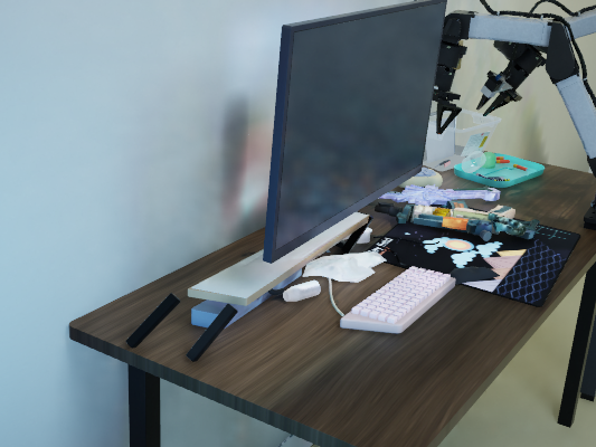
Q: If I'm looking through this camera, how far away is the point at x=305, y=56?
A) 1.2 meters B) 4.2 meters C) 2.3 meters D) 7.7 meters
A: A
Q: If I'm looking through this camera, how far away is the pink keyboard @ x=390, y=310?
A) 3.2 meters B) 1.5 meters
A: B
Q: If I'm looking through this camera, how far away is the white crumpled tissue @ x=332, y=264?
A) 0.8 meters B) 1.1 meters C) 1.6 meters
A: C
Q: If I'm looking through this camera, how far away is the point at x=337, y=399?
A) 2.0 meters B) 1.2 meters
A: B
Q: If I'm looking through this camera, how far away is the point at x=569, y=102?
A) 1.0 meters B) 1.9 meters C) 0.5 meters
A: B
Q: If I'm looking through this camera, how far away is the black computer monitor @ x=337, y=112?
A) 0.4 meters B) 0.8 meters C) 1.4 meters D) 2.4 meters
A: C
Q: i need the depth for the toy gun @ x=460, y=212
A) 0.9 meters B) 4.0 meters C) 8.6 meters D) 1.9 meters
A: D
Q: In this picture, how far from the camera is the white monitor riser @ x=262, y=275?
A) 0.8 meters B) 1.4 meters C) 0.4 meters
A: B
